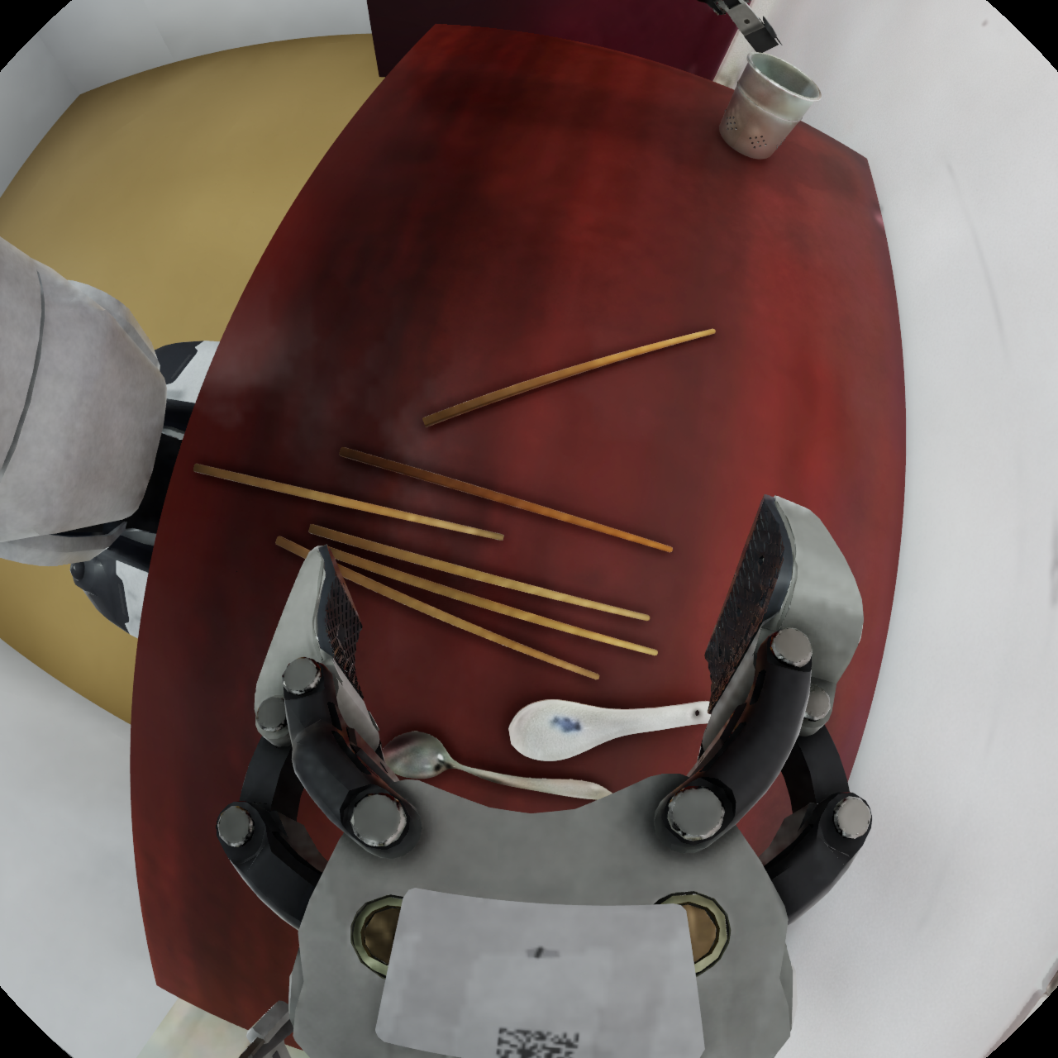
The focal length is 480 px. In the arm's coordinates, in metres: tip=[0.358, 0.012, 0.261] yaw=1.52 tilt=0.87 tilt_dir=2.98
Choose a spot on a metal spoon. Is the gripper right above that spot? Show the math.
Metal spoon: pixel (435, 760)
Where the gripper would land: (507, 552)
Gap right in the image ~ -0.056 m
Gap up in the image ~ -0.142 m
Image right, in the arm's axes = (cos(yaw), sin(yaw)) = (cos(1.52), sin(1.52)) = (0.051, 0.999)
Image up, in the arm's axes = (-sin(yaw), cos(yaw)) = (-0.999, 0.051)
Move = gap right * image right + gap up * image up = -0.056 * (0.051, 0.999) + (-0.142) * (-0.999, 0.051) = (0.139, -0.063) m
New position = tip + move = (0.358, 0.012) + (0.139, -0.063) = (0.497, -0.051) m
Distance to move = sqrt(0.139**2 + (-0.063)**2) = 0.153 m
Lined up (within 0.02 m)? 0.153 >= 0.02, so no
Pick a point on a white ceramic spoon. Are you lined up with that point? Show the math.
White ceramic spoon: pixel (584, 728)
Where the gripper would land: (507, 552)
Gap right in the image ~ 0.048 m
Gap up in the image ~ -0.124 m
Image right, in the arm's axes = (cos(yaw), sin(yaw)) = (cos(1.52), sin(1.52)) = (0.051, 0.999)
Image up, in the arm's axes = (-sin(yaw), cos(yaw)) = (-0.999, 0.051)
Move = gap right * image right + gap up * image up = 0.048 * (0.051, 0.999) + (-0.124) * (-0.999, 0.051) = (0.126, 0.042) m
New position = tip + move = (0.358, 0.012) + (0.126, 0.042) = (0.484, 0.054) m
Distance to move = sqrt(0.126**2 + 0.042**2) = 0.133 m
Lined up (within 0.02 m)? 0.133 >= 0.02, so no
